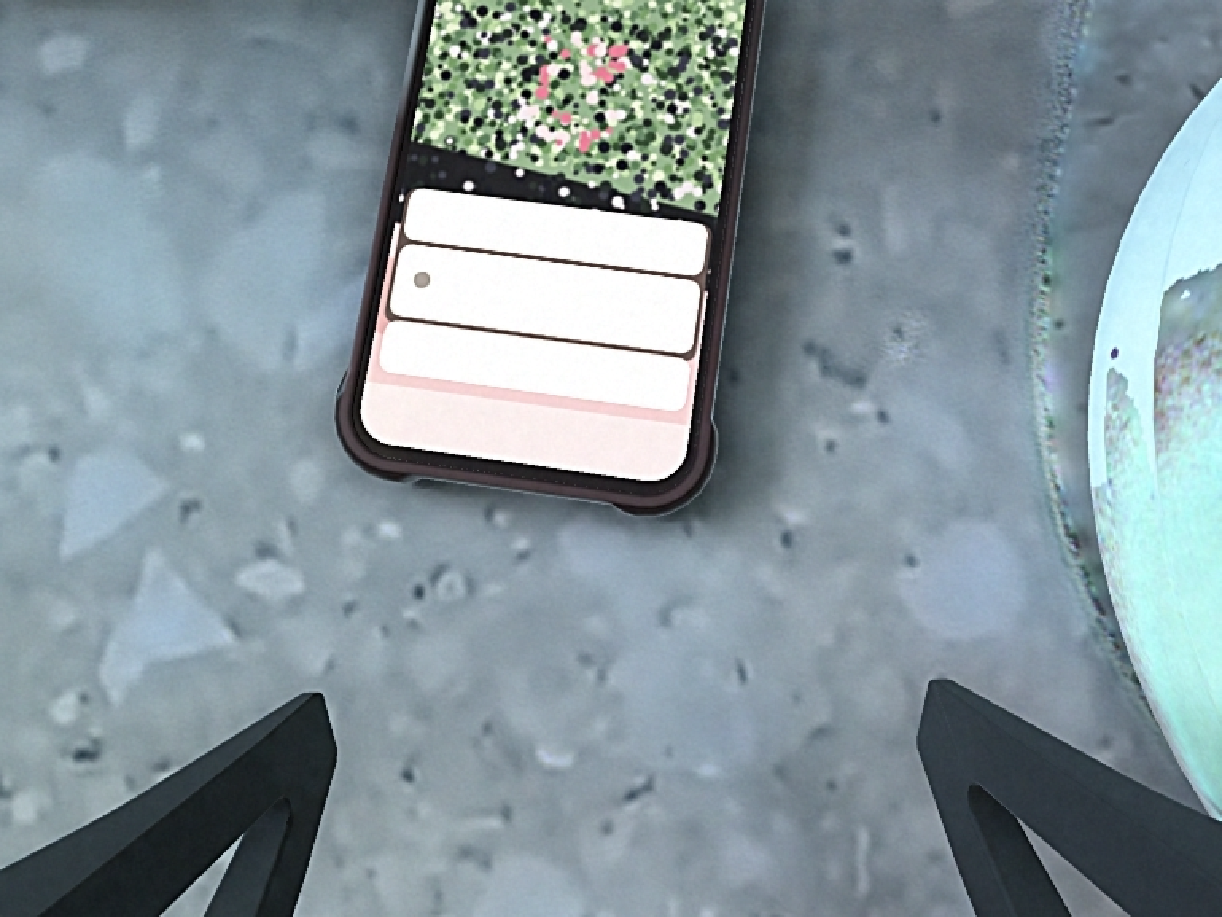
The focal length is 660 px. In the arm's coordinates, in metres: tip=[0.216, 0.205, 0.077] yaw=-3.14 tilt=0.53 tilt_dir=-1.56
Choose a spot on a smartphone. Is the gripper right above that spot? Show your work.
Smartphone: at (556, 140)
Going straight down, the gripper lands at: (624, 666)
Offset right in the picture ≈ -0.013 m
Offset up in the picture ≈ 0.118 m
Picture right, in the arm's axes = (cos(yaw), sin(yaw)) = (cos(-3.14), sin(-3.14)) = (-1.000, -0.002)
Picture up, in the arm's axes = (-sin(yaw), cos(yaw)) = (0.002, -1.000)
Move = offset right * picture right + offset up * picture up = -0.013 * (-1.000, -0.002) + 0.118 * (0.002, -1.000) = (0.013, -0.118) m
Goal = tip + move = (0.216, 0.205) + (0.013, -0.118) = (0.229, 0.087) m
Distance to move = sqrt(0.013^2 + (-0.118)^2) = 0.119 m
Lined up (within 0.02 m)? 0.119 >= 0.02, so no
